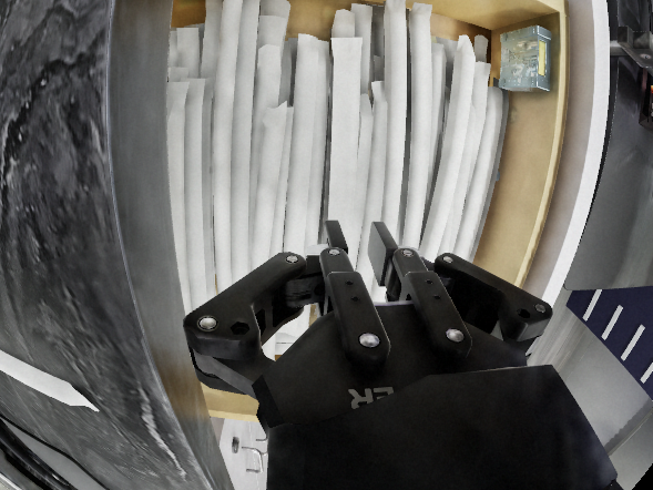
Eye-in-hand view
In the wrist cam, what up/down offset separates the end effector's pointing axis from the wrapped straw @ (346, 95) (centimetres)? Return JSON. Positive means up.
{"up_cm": 7.9}
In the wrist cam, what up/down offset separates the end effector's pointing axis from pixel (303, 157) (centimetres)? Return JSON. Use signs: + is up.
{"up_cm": 3.8}
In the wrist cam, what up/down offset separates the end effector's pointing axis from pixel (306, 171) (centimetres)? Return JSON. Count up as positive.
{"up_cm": 2.9}
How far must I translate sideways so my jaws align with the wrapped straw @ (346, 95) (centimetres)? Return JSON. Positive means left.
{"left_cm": 0.3}
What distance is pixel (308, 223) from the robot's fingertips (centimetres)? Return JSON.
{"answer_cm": 4.8}
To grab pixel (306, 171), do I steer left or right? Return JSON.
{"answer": "left"}
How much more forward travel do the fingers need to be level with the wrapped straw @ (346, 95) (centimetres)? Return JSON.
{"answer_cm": 2.9}
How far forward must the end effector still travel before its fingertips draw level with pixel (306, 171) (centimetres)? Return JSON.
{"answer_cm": 3.9}
